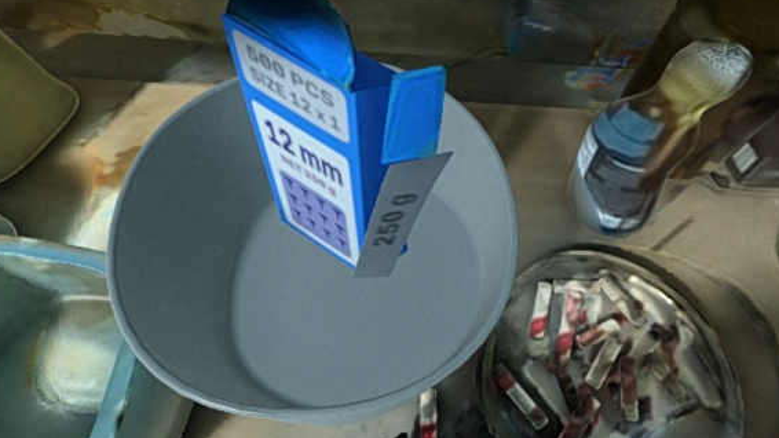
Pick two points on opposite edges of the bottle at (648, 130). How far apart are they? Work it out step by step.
Real size ≈ 10.9 cm
Opposite edges: (583, 224), (713, 37)
Apparent size = √((713 − 583)² + (224 − 37)²) = 228 px
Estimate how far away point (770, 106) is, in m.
0.207
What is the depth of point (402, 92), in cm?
13.8
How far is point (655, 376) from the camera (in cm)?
21.1
